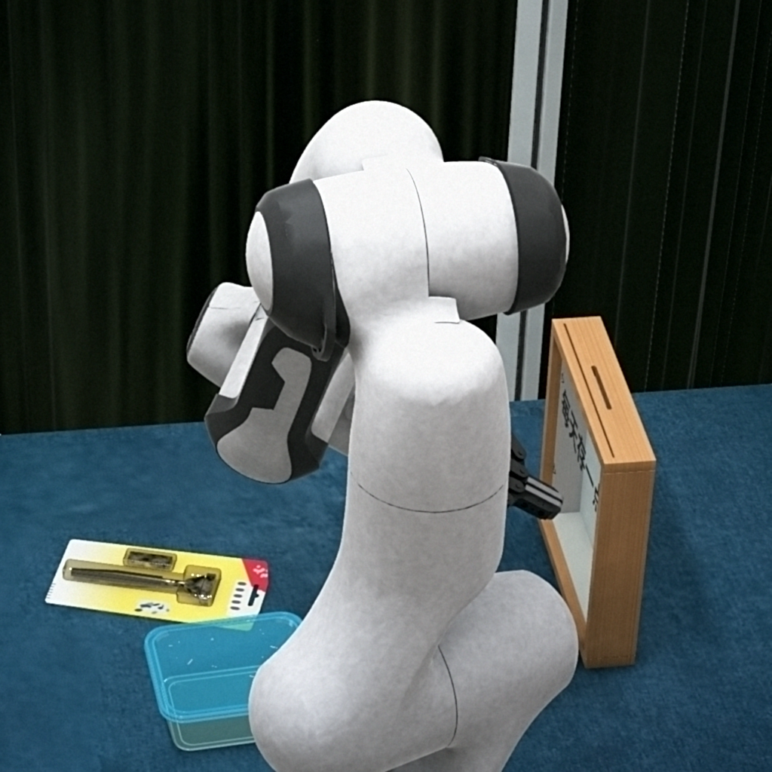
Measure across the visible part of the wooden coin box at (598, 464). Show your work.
Physical size ≈ 29.8 cm
Endpoints: (583, 661), (608, 336)
Apparent size = sqrt((608 - 583)^2 + (661 - 336)^2) = 326 px
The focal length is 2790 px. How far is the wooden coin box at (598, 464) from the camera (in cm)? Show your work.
Depth = focal length * physical size / apparent size = 2790 * 29.8 / 326 = 255.0 cm
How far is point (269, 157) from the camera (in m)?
2.762
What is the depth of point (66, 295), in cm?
285.7
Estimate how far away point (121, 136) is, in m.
2.743
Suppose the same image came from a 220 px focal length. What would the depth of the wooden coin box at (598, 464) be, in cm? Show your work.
Depth = focal length * physical size / apparent size = 220 * 29.8 / 326 = 20.1 cm
